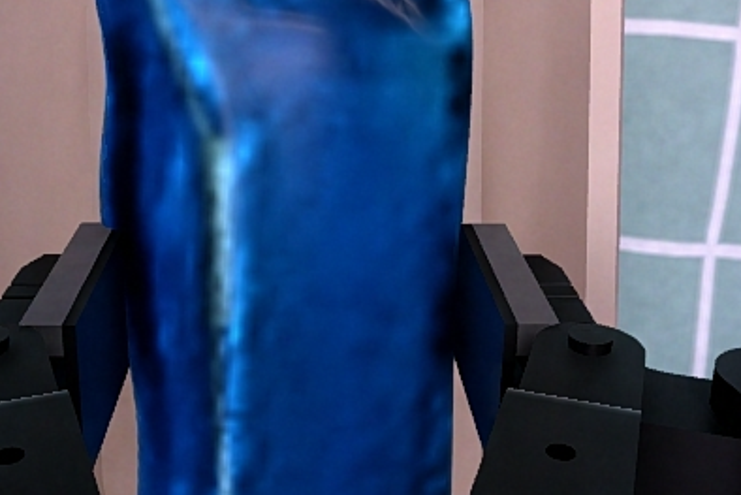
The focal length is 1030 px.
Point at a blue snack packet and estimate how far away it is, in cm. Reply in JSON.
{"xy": [292, 115], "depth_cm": 14.3}
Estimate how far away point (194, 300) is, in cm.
14.7
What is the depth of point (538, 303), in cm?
12.6
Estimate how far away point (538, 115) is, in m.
0.192
